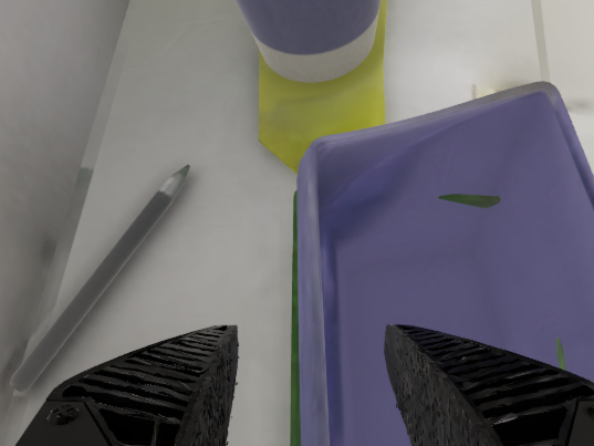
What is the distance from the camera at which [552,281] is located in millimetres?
182

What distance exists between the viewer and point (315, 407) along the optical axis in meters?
0.12

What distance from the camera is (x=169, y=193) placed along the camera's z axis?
0.26 meters

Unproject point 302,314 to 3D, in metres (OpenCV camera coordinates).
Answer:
(0.001, 0.026, 0.150)

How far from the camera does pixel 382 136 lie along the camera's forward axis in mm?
159

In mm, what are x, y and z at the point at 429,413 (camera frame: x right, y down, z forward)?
(26, 37, 104)

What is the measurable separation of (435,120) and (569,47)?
0.17 m

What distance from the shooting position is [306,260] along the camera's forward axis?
144mm

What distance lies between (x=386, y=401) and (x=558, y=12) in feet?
0.72

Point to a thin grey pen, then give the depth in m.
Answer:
(175,185), 0.264 m

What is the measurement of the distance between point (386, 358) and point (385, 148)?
7.3cm

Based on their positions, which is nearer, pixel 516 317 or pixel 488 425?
pixel 488 425

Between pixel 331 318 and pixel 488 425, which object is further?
pixel 331 318

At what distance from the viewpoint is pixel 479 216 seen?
215 mm

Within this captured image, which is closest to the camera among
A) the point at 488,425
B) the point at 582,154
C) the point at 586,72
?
the point at 488,425

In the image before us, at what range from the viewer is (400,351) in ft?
0.41

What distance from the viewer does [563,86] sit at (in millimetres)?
267

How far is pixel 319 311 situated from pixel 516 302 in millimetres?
102
